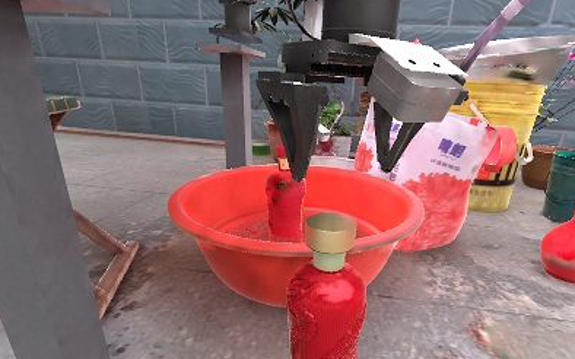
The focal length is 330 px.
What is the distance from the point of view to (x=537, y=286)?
1.902 ft

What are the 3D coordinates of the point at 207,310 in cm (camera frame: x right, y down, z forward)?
(-12.7, 22.0, 53.7)

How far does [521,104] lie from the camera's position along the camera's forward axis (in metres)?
0.870

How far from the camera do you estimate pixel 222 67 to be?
86.7 cm

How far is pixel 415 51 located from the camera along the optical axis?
0.683 ft

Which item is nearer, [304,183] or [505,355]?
[505,355]

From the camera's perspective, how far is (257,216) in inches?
31.24

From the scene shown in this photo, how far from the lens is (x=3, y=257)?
32.5cm

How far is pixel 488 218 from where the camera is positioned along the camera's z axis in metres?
0.923

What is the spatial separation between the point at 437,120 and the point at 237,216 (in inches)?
23.98

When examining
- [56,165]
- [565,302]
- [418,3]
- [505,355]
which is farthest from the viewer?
[418,3]

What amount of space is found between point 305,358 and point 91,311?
10.02 inches

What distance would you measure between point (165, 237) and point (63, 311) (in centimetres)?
45.5

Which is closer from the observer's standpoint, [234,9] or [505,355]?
[505,355]

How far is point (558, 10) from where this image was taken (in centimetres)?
135.6

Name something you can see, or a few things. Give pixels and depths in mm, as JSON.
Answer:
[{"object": "large steel basin", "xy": [537, 63], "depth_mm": 827}]

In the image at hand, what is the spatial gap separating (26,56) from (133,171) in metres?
1.126

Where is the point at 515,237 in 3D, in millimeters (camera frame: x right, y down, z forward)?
(606, 156, 796)
